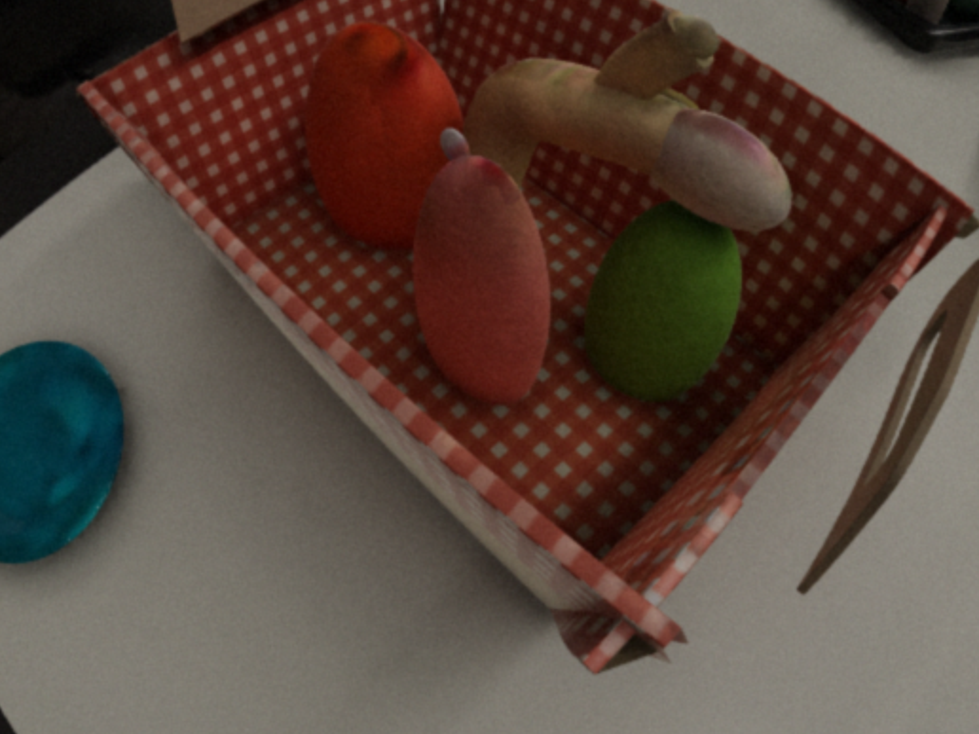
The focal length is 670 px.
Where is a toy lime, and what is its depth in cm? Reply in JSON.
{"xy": [683, 308], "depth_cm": 19.2}
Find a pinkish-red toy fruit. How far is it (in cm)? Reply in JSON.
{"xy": [484, 340], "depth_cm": 19.7}
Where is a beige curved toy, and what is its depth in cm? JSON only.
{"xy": [740, 183], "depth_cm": 15.7}
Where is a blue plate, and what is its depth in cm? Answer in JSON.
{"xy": [23, 427], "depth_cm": 23.6}
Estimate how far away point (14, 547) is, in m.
0.20
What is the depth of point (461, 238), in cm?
17.0
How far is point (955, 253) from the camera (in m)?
0.29
